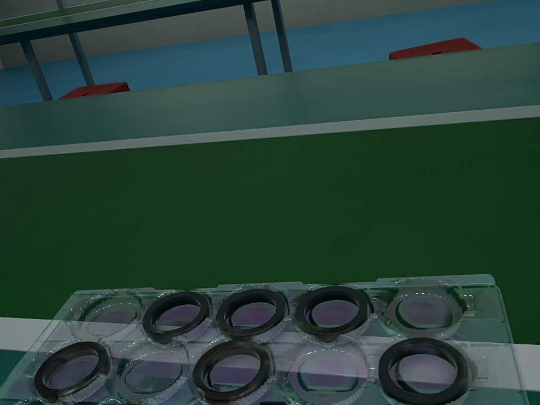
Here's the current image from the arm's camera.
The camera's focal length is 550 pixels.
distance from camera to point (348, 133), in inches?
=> Approximately 29.8 inches.
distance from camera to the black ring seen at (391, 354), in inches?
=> Approximately 14.5 inches.
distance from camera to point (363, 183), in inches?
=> Approximately 24.4 inches.
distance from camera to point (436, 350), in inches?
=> Approximately 14.6 inches.
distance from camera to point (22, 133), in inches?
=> Approximately 43.2 inches.
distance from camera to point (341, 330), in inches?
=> Approximately 15.7 inches.
